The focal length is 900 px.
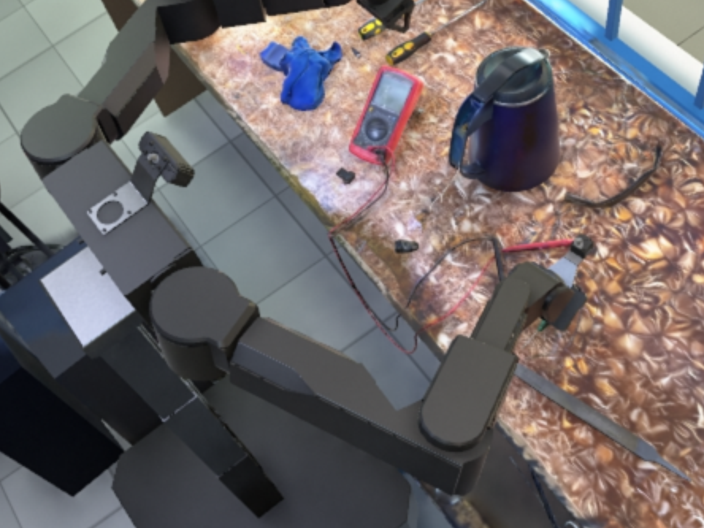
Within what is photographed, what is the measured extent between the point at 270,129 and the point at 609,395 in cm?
82.1

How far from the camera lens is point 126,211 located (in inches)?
48.91

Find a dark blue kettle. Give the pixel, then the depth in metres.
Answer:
(527, 108), 1.454 metres

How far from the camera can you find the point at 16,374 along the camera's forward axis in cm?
203.5

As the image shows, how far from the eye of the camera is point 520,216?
1.594 metres

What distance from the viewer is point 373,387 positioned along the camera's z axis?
110.7 cm

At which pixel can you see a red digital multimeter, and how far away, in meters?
(390, 105), 1.658 meters

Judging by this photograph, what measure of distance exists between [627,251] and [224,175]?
177.5cm

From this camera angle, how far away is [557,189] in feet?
5.281

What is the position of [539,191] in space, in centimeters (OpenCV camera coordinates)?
(33.2, -12.9, 161.4)

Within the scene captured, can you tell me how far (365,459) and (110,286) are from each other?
1.068 metres

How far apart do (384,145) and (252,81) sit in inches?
14.19

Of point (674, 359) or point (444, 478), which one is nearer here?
point (444, 478)

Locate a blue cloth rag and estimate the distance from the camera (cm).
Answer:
(308,89), 177.9 cm

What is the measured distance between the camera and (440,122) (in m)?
1.722

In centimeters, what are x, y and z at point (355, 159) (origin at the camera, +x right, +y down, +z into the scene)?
(0.7, -19.9, 171.2)

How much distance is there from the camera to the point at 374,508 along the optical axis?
2149 mm

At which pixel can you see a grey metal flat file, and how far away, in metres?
(568,401), 1.411 metres

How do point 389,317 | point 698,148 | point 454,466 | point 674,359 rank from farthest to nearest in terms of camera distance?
point 389,317
point 698,148
point 674,359
point 454,466

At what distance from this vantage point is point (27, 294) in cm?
206.7

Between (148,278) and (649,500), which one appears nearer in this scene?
(148,278)
